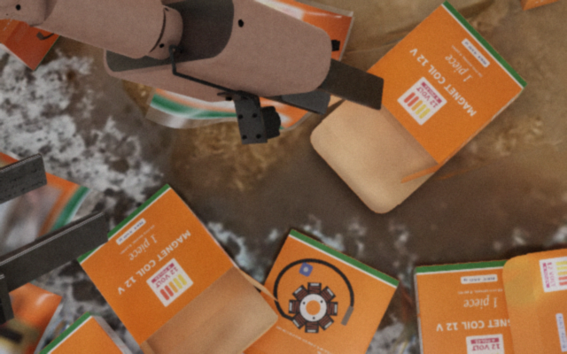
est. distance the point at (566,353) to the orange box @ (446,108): 9.2 in
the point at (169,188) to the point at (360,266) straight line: 7.1 in
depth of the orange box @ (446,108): 41.3 in
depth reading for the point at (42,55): 43.7 in
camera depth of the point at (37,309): 41.9 in
